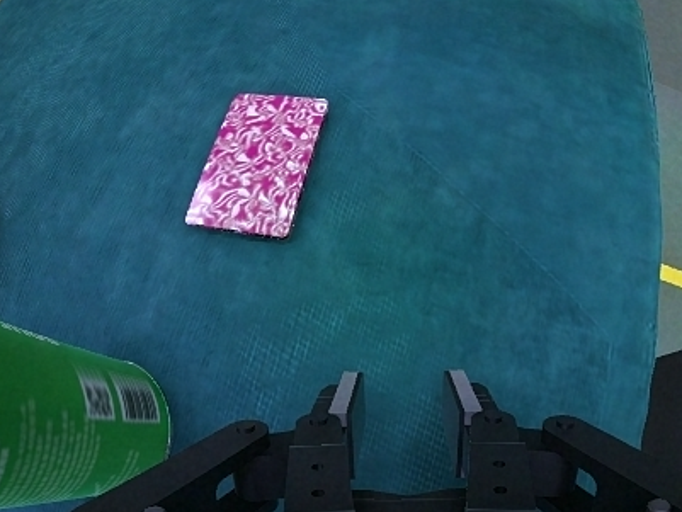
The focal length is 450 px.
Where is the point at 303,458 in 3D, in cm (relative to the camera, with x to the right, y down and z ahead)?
(-0.8, 4.1, 8.4)

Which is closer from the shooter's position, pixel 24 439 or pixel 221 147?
pixel 24 439

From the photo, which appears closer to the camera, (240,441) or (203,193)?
(240,441)

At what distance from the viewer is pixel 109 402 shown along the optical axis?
0.489ft

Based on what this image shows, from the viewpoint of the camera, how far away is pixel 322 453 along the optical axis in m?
0.085

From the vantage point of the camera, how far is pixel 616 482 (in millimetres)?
72

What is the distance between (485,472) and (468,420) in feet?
0.133

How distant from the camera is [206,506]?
8.5cm

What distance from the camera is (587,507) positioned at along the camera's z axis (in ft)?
0.284

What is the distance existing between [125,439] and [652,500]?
17.4cm

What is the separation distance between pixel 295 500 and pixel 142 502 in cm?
3.3

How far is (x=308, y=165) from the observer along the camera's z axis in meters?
0.232

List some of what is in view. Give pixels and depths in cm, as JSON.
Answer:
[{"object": "pink patterned rectangle", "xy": [264, 198], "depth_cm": 22.3}]

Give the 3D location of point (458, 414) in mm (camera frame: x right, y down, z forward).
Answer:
(32, 44, 115)

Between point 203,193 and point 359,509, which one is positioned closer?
point 359,509

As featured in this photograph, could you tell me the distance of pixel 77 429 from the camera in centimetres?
12.5

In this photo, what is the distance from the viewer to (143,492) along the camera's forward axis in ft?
0.252

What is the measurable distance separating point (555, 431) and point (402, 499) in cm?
4.5
